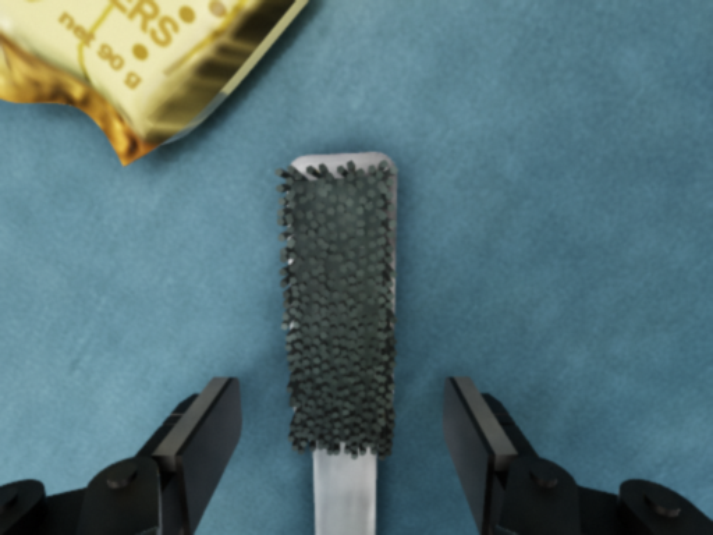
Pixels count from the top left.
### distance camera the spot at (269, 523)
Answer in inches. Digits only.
6.0

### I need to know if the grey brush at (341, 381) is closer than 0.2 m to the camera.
Yes.

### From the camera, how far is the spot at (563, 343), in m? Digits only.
0.135

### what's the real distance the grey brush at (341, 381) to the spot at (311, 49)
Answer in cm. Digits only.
10.4

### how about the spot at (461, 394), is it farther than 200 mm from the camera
No.

